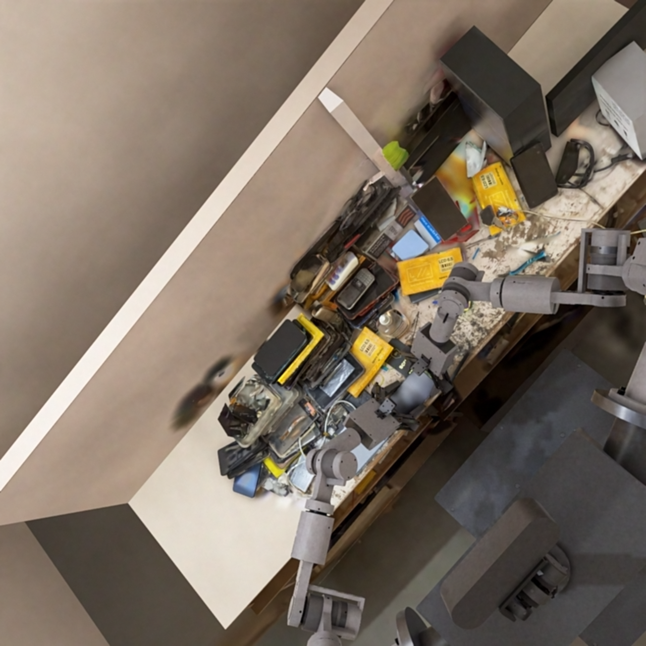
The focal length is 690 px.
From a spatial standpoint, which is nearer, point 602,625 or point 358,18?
point 358,18

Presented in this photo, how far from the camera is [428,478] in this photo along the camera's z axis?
241.8 centimetres

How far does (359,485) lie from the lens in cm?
193.4

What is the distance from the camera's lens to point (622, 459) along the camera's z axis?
917 mm

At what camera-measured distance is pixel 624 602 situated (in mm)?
1782

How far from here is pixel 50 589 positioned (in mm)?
2828

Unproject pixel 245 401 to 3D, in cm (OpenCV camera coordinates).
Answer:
(-20.1, 20.3, 179.4)

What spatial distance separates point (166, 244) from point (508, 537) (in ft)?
6.48

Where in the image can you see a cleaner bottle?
(393, 330)

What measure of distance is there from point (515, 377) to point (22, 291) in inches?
60.61

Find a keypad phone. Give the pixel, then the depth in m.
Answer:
(365,276), 1.754 m

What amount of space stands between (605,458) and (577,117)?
108.0 centimetres

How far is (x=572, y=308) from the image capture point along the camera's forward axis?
82.39 inches

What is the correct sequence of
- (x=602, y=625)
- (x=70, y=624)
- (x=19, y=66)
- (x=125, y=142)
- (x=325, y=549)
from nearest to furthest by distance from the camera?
(x=325, y=549)
(x=19, y=66)
(x=602, y=625)
(x=125, y=142)
(x=70, y=624)

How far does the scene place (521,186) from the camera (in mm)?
1644

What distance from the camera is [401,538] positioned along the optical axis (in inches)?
95.50

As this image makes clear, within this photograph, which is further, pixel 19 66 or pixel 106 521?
pixel 106 521

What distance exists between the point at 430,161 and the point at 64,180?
1024mm

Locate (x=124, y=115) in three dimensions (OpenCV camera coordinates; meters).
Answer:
(-0.559, -0.583, 1.951)
